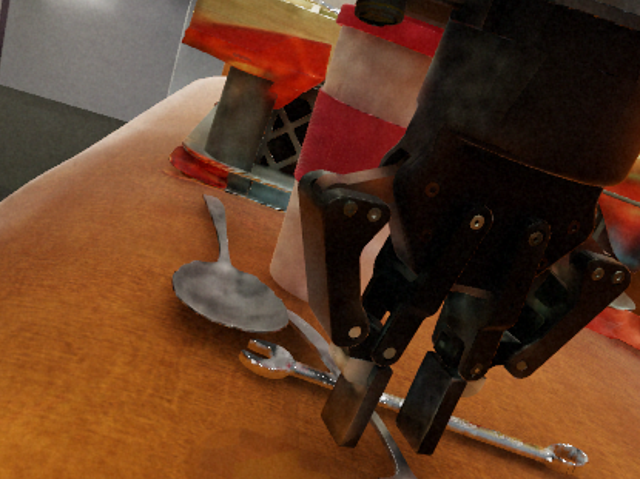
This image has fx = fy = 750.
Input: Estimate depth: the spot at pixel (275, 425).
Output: 12.1 inches.
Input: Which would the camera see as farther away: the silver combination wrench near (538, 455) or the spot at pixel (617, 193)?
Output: My answer is the spot at pixel (617, 193).
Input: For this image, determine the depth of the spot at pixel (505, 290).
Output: 10.8 inches, roughly.
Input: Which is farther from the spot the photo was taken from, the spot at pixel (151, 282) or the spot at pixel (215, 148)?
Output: The spot at pixel (215, 148), it's more distant.
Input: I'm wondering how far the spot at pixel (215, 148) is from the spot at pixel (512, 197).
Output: Just about 14.8 inches.
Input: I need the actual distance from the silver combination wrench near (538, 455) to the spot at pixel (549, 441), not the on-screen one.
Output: Estimated: 1.5 inches.
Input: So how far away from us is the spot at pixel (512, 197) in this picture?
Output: Around 10.5 inches.
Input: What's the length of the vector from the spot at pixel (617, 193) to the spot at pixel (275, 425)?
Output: They're about 15.7 inches apart.
